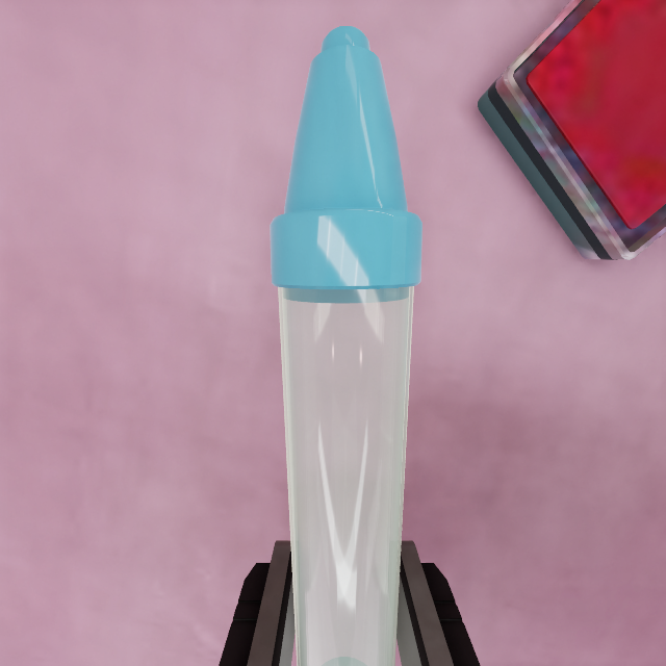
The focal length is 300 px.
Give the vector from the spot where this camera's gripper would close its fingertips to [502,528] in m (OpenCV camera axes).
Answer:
(0.082, 0.025, 0.063)

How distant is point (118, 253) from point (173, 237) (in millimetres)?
24

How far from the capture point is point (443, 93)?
108 mm

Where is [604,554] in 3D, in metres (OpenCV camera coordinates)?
(0.140, 0.115, 0.155)

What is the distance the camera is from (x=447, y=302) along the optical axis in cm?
12.5

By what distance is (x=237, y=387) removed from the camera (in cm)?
13.4

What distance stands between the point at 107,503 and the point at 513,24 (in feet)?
0.859

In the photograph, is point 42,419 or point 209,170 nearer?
point 209,170

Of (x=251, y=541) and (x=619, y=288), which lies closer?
(x=619, y=288)

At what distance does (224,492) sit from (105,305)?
0.332 ft

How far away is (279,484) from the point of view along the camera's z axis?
0.476 feet

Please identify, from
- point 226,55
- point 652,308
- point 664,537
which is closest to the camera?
point 226,55

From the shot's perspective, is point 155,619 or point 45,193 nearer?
point 45,193

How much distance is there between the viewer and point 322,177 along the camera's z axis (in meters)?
0.049

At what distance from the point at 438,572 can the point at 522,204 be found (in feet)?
0.427

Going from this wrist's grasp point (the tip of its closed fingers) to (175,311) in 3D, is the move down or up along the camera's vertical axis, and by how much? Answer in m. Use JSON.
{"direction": "up", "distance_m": 0.083}

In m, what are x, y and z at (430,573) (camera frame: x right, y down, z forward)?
(0.027, 0.068, 0.084)

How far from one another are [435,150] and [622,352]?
0.388ft

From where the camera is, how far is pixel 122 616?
6.45 inches

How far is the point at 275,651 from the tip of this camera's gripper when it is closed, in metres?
0.030

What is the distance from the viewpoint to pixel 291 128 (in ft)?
0.363

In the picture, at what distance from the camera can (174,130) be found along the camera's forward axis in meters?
0.111

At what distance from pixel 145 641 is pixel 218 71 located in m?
0.281

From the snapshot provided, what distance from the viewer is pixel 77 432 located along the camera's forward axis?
0.139 meters

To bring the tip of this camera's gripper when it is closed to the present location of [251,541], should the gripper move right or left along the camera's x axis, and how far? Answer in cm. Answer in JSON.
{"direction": "left", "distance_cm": 4.5}

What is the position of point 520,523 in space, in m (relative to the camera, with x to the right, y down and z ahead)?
(0.095, 0.096, 0.150)

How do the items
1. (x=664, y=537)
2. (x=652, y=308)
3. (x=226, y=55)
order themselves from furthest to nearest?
(x=664, y=537)
(x=652, y=308)
(x=226, y=55)
